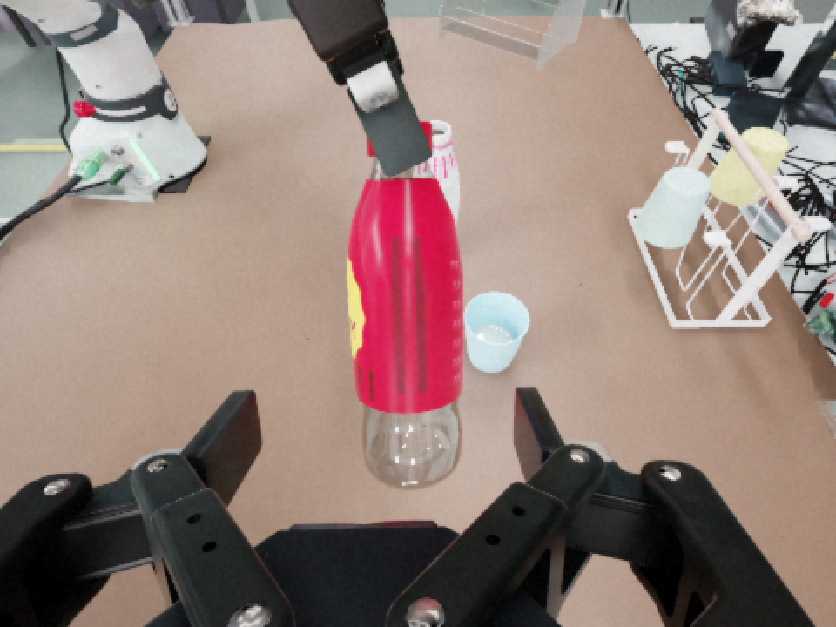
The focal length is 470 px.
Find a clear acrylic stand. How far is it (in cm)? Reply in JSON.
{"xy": [455, 13], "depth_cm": 116.2}
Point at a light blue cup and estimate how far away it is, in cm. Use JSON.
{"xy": [493, 323], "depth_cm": 60.4}
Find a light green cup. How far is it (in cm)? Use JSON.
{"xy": [680, 222], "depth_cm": 59.6}
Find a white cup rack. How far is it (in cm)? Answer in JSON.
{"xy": [798, 235], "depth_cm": 49.3}
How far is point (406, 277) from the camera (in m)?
0.202
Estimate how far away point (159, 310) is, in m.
0.653
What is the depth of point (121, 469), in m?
0.519
